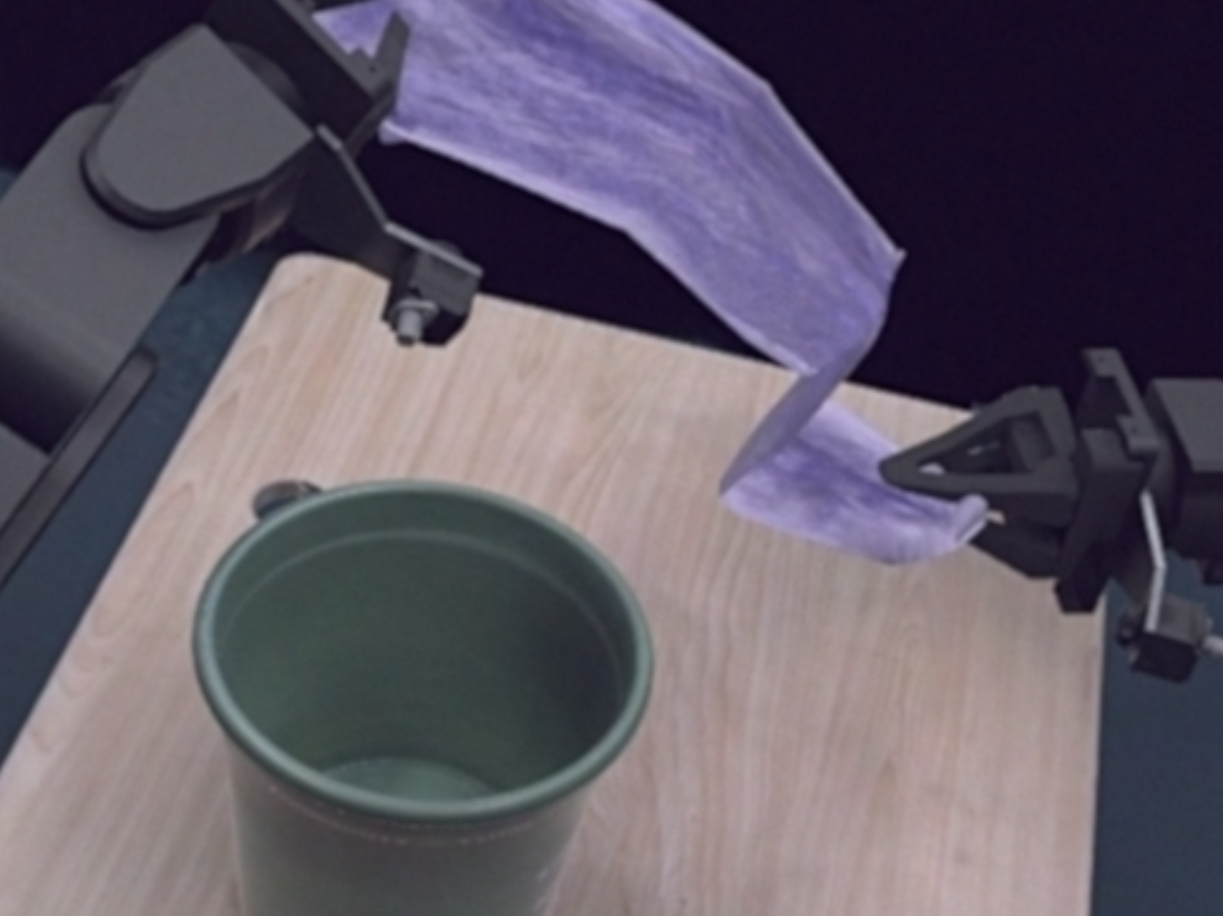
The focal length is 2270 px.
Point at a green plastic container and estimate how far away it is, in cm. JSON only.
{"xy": [356, 683], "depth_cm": 122.8}
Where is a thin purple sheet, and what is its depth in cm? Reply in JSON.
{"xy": [577, 122], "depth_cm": 84.7}
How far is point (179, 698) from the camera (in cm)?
129.1
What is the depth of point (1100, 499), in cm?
93.5
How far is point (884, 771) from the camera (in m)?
1.33
